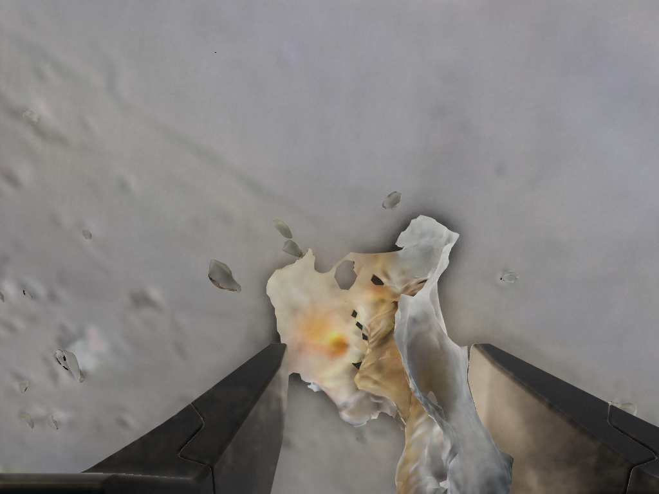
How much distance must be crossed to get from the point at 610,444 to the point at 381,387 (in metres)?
0.064

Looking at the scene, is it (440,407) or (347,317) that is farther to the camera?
(347,317)

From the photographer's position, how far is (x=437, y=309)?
0.104m

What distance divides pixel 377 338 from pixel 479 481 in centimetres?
5.3

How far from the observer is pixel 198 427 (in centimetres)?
6.8

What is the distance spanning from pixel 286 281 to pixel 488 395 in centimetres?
5.5

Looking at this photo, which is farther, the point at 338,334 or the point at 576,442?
the point at 338,334

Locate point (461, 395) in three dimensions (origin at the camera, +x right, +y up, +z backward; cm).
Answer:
(2.5, -2.8, -8.6)

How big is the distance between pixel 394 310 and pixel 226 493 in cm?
6.9

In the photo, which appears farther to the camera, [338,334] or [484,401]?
[338,334]

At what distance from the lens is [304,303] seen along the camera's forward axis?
12.0 centimetres

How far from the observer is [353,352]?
0.399 feet

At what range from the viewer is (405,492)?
0.296 ft

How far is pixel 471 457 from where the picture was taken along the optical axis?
7.7 centimetres

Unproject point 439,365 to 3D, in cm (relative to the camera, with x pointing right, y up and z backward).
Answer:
(2.0, -2.2, -8.4)

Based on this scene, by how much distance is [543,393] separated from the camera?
8.0 centimetres

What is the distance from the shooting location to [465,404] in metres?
0.085

